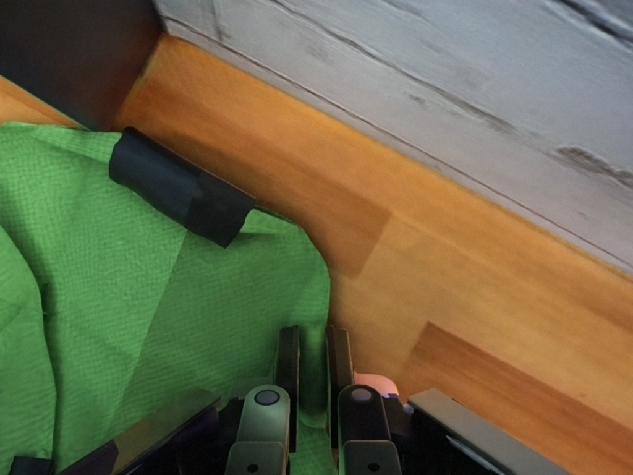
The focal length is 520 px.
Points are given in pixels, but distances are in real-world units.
Q1. how far between the point at (x=467, y=80) and the point at (x=475, y=25)
Round it.
A1. About 2 cm.

Q2. What's the distance to the point at (x=475, y=25) from the camera position? Round it.
A2. About 9 cm.

Q3. the point at (x=389, y=425) or the point at (x=205, y=39) nearer to camera
A3. The point at (x=389, y=425).

